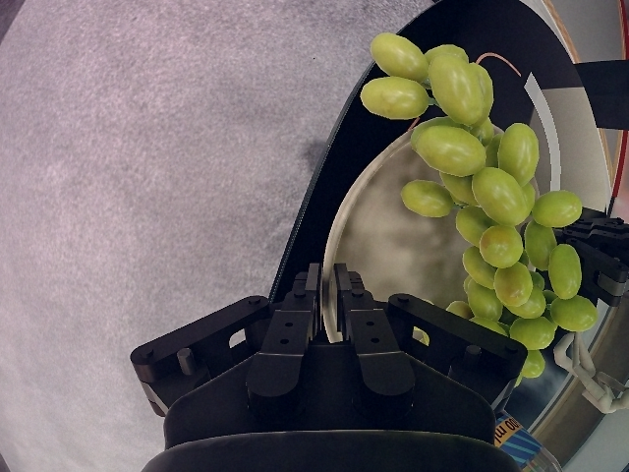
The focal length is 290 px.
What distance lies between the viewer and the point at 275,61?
1.569ft

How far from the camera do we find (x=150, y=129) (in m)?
0.450

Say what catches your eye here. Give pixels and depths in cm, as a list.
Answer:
- beige figure sculpture [594, 388]: 25.9 cm

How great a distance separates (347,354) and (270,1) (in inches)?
24.64

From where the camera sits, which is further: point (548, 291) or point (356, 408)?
point (548, 291)

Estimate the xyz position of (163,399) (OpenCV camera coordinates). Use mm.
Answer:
(-43, 47, 65)

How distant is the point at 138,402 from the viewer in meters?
0.581

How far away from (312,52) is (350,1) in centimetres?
16.7

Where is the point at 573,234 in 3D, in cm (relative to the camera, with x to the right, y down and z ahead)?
(19.3, -0.1, 15.3)

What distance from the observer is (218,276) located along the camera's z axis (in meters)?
0.560

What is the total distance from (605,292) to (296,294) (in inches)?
7.31

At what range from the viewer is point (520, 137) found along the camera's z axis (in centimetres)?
9.7

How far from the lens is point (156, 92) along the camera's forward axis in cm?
43.4

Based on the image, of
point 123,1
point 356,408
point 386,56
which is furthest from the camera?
point 123,1

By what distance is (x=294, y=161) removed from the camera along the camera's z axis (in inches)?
21.32

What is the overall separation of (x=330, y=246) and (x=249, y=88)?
0.462 m

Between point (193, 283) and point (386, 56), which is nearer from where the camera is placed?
point (386, 56)

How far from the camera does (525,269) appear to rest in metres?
0.108
